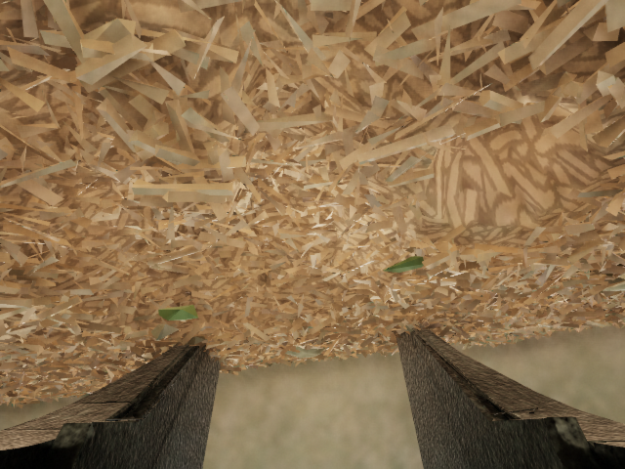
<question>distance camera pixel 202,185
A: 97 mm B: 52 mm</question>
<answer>B: 52 mm</answer>
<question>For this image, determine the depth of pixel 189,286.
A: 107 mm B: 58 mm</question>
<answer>A: 107 mm</answer>
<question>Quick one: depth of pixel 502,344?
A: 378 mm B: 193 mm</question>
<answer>B: 193 mm</answer>
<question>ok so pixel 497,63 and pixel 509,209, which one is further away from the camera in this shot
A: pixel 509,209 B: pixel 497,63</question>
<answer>A: pixel 509,209</answer>
